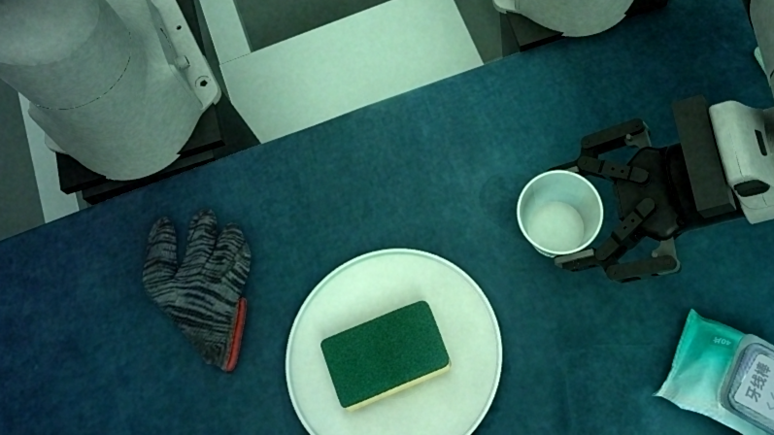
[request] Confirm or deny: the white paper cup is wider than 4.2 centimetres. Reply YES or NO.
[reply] YES.
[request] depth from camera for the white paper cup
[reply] 83.2 centimetres.
